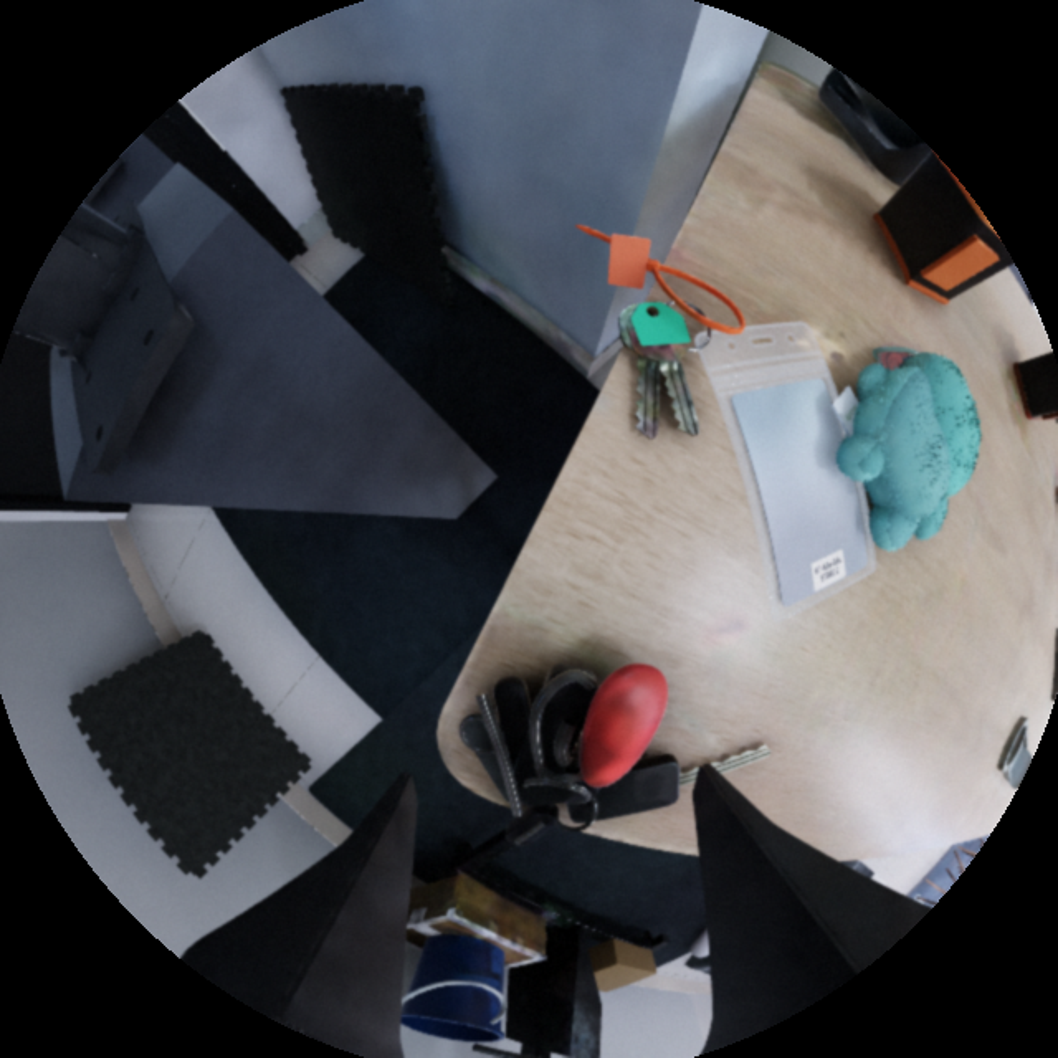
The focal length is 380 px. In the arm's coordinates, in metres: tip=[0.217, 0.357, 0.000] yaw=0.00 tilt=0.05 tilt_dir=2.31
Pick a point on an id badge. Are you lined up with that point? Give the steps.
Id badge: at (771, 448)
Going straight down, the gripper lands at: (554, 723)
Error right in the image: about 0.084 m
Error up in the image: about 0.097 m
Image right, in the arm's axes = (cos(yaw), sin(yaw)) = (cos(0.00), sin(0.00)) = (1.000, 0.000)
Image up, in the arm's axes = (-sin(yaw), cos(yaw)) = (0.000, 1.000)
Move = error right * image right + error up * image up = 0.084 * (1.000, 0.000) + 0.097 * (0.000, 1.000) = (0.084, 0.097) m
New position = tip + move = (0.217, 0.357) + (0.084, 0.097) = (0.301, 0.454) m
Length of the move = sqrt(0.084^2 + 0.097^2) = 0.128 m
Lined up (within 0.02 m)? 0.128 >= 0.02, so no
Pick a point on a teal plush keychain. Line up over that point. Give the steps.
Teal plush keychain: at (919, 452)
Going straight down, the gripper lands at: (554, 723)
Error right in the image: about 0.142 m
Error up in the image: about 0.096 m
Image right, in the arm's axes = (cos(yaw), sin(yaw)) = (cos(0.00), sin(0.00)) = (1.000, 0.000)
Image up, in the arm's axes = (-sin(yaw), cos(yaw)) = (0.000, 1.000)
Move = error right * image right + error up * image up = 0.142 * (1.000, 0.000) + 0.096 * (0.000, 1.000) = (0.142, 0.096) m
New position = tip + move = (0.217, 0.357) + (0.142, 0.096) = (0.359, 0.453) m
Length of the move = sqrt(0.142^2 + 0.096^2) = 0.171 m
Lined up before moving (within 0.02 m)? 0.171 >= 0.02, so no
